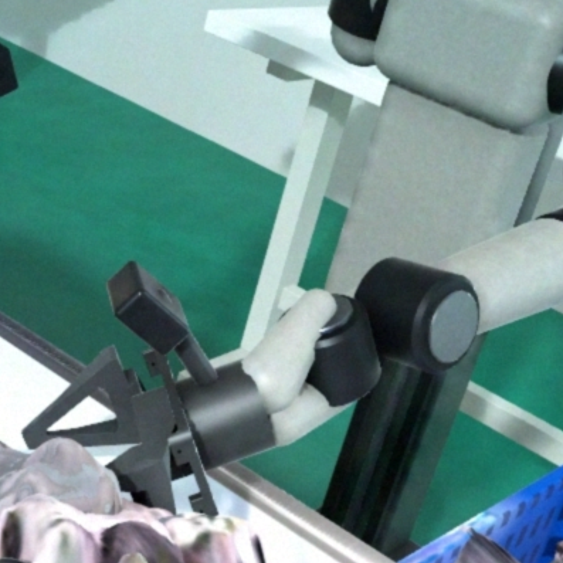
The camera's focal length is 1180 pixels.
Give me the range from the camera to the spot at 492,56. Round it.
Roughly 118 cm

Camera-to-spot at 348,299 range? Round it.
Roughly 74 cm

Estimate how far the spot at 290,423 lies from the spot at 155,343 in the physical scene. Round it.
Roughly 10 cm

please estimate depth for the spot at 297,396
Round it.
Roughly 70 cm

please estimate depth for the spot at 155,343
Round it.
Roughly 65 cm

